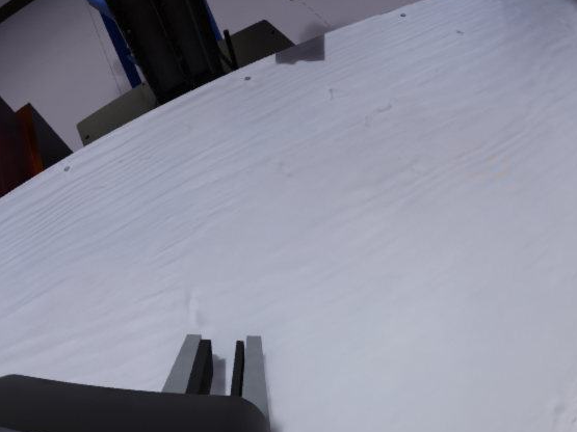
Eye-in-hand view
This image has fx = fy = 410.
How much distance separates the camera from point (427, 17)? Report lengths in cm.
about 21.4 centimetres
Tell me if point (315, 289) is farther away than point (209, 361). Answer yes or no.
yes
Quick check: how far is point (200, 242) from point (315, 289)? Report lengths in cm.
about 5.1 centimetres
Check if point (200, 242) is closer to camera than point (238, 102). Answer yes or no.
yes
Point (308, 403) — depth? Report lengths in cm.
about 13.3 centimetres
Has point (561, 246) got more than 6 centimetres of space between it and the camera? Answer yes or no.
yes
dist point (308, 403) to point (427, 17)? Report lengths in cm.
about 21.5 centimetres
